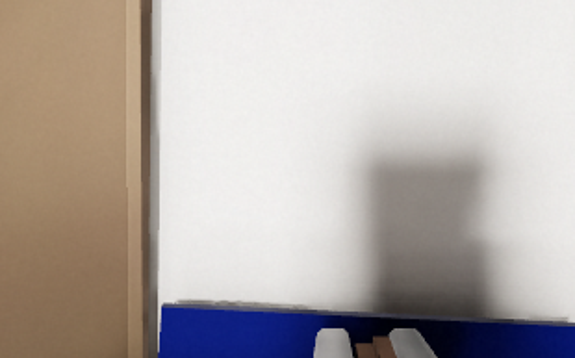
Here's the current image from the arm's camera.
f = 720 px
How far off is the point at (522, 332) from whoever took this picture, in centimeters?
9.7 centimeters.

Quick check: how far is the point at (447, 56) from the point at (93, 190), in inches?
2.1 inches.

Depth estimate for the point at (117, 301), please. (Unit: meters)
0.097 meters.

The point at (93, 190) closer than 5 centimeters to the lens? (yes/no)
No.

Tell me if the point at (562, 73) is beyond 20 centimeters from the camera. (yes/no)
No.

